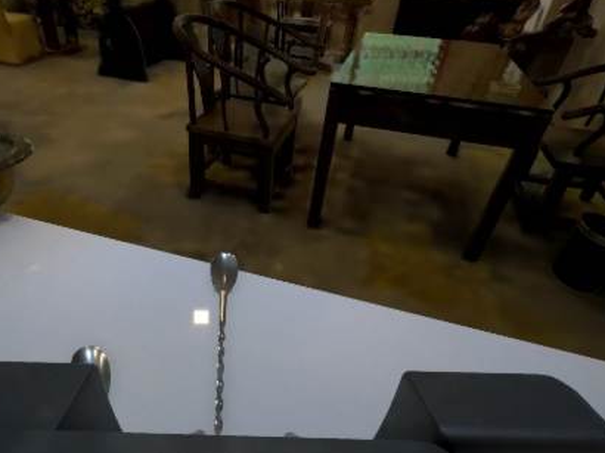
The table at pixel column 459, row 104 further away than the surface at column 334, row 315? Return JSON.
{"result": true}
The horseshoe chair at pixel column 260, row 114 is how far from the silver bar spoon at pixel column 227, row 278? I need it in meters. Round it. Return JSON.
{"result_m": 1.85}
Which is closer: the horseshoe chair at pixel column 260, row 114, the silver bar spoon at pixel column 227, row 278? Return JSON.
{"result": "silver bar spoon"}
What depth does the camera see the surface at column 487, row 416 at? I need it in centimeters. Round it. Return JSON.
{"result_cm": 5}
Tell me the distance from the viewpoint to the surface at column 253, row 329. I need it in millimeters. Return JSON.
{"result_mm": 241}
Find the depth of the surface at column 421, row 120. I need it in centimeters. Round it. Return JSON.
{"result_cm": 191}
